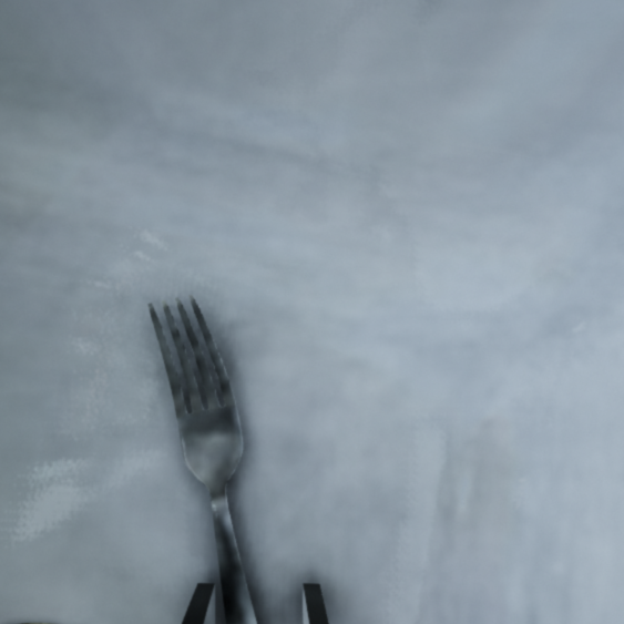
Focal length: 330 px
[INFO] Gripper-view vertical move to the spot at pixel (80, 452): up
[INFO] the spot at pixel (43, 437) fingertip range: 11 centimeters
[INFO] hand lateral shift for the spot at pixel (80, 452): 8 centimeters left
